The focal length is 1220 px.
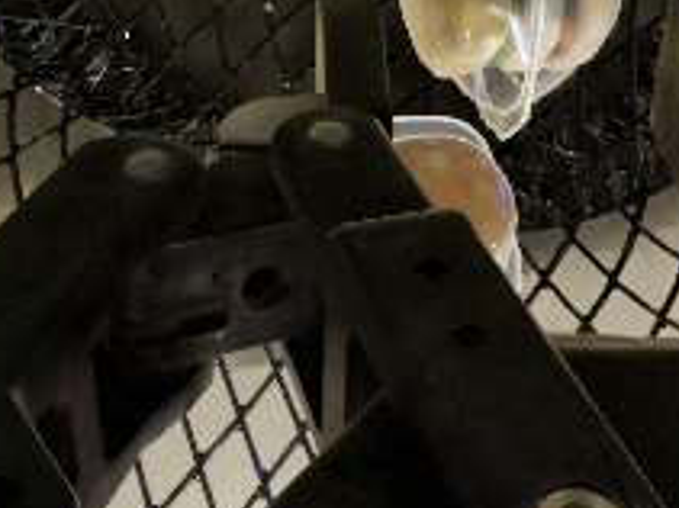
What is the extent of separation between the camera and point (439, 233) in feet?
0.331

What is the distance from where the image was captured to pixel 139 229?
109mm

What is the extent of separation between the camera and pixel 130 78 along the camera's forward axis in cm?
19.7

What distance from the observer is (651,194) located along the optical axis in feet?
0.709

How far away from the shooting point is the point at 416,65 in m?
0.202

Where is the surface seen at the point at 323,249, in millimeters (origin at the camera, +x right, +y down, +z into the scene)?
(-1, 0, 106)

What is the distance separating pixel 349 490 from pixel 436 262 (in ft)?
0.068

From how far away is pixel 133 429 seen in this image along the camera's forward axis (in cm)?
12.0

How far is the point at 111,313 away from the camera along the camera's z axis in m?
0.128

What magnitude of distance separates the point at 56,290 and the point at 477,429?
0.038 meters

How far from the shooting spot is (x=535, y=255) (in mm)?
227

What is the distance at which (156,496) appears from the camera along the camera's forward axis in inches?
10.39

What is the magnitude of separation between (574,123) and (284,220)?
0.099 m

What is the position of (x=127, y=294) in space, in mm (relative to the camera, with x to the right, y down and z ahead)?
(-21, 4, 121)

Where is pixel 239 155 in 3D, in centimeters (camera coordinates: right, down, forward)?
(-1.1, -1.1, 13.0)
